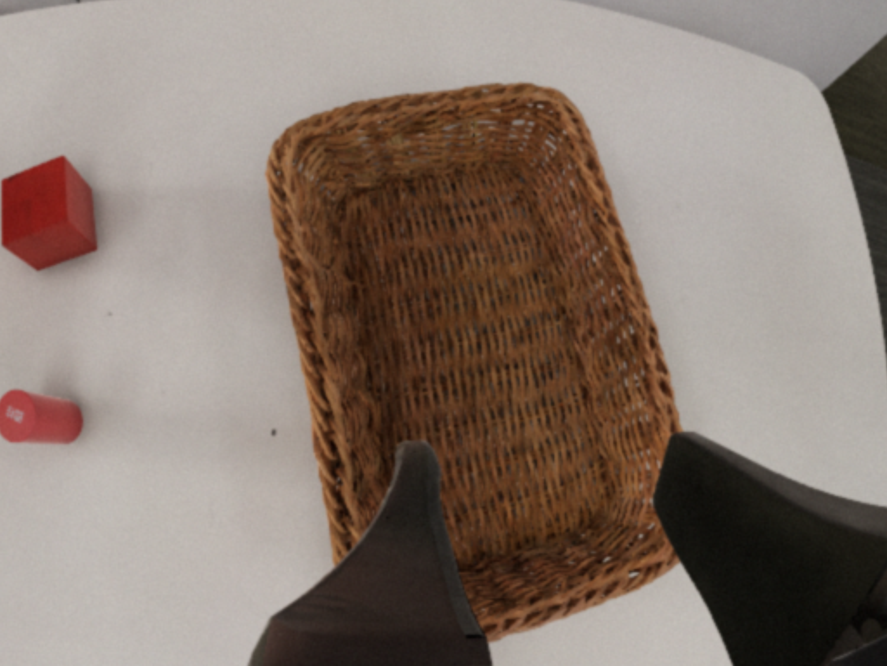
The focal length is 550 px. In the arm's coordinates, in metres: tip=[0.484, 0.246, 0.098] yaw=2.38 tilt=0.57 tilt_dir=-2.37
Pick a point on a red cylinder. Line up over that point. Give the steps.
Red cylinder: at (42, 420)
Going straight down, the gripper lands at: (432, 464)
Error right in the picture ≈ -0.215 m
Error up in the picture ≈ 0.011 m
Picture right, in the arm's axes = (cos(yaw), sin(yaw)) = (cos(2.38), sin(2.38)) = (-0.724, 0.690)
Picture up, in the arm's axes = (-sin(yaw), cos(yaw)) = (-0.690, -0.724)
Move = error right × picture right + error up × picture up = -0.215 × (-0.724, 0.690) + 0.011 × (-0.690, -0.724) = (0.148, -0.156) m
Target = tip + move = (0.484, 0.246) + (0.148, -0.156) = (0.632, 0.090) m
Length of the move = √(0.148² + (-0.156)²) = 0.215 m
Lined up before moving (within 0.02 m)? 0.215 ≥ 0.02, so no
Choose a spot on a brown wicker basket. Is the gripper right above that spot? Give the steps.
Brown wicker basket: at (324, 245)
Going straight down, the gripper lands at: (432, 464)
Error right in the picture ≈ -0.064 m
Error up in the picture ≈ 0.122 m
Picture right, in the arm's axes = (cos(yaw), sin(yaw)) = (cos(2.38), sin(2.38)) = (-0.724, 0.690)
Picture up, in the arm's axes = (-sin(yaw), cos(yaw)) = (-0.690, -0.724)
Move = error right × picture right + error up × picture up = -0.064 × (-0.724, 0.690) + 0.122 × (-0.690, -0.724) = (-0.038, -0.132) m
Target = tip + move = (0.484, 0.246) + (-0.038, -0.132) = (0.446, 0.114) m
Length of the move = √((-0.038)² + (-0.132)²) = 0.137 m
Lined up (within 0.02 m)? 0.137 ≥ 0.02, so no
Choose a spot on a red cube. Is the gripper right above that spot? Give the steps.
Red cube: at (49, 191)
Going straight down, the gripper lands at: (432, 464)
Error right in the picture ≈ -0.239 m
Error up in the picture ≈ 0.149 m
Picture right, in the arm's axes = (cos(yaw), sin(yaw)) = (cos(2.38), sin(2.38)) = (-0.724, 0.690)
Picture up, in the arm's axes = (-sin(yaw), cos(yaw)) = (-0.690, -0.724)
Move = error right × picture right + error up × picture up = -0.239 × (-0.724, 0.690) + 0.149 × (-0.690, -0.724) = (0.070, -0.273) m
Target = tip + move = (0.484, 0.246) + (0.070, -0.273) = (0.554, -0.027) m
Length of the move = √(0.070² + (-0.273)²) = 0.282 m
Lined up (within 0.02 m)? 0.282 ≥ 0.02, so no
